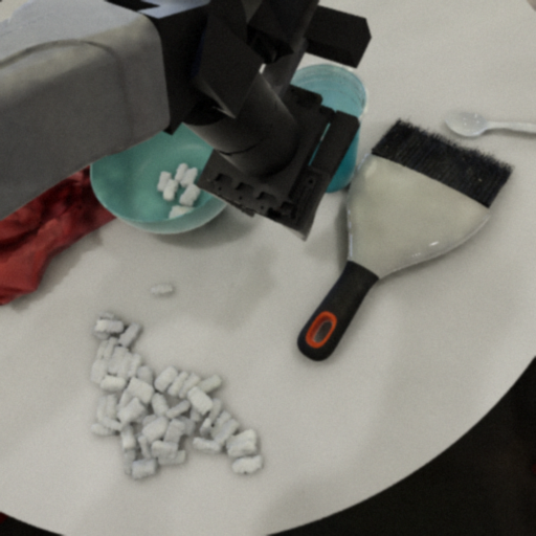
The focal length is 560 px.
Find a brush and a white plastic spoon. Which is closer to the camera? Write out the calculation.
Brush: pixel (393, 197), depth ≈ 57.3 cm
White plastic spoon: pixel (459, 123), depth ≈ 63.3 cm
Depths: 57.3 < 63.3
Closer: brush
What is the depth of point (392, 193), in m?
0.576
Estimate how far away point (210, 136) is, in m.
0.345
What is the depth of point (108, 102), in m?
0.235
